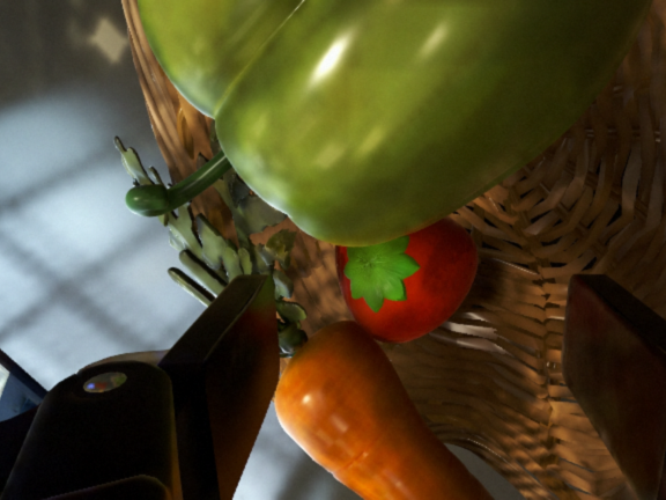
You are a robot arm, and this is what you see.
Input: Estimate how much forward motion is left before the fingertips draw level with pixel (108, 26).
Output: 11.7 centimeters
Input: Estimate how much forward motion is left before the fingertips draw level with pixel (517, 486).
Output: 3.4 centimeters
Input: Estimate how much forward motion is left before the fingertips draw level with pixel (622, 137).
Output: 4.5 centimeters
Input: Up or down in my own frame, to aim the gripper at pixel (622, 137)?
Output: up
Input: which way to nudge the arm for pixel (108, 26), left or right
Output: left
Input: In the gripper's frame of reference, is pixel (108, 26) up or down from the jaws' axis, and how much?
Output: 7.0 centimeters up
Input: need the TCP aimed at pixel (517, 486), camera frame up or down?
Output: down
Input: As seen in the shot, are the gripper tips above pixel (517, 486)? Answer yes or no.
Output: yes
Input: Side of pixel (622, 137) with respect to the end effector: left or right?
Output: right
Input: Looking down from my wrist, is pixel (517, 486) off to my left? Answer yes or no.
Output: no
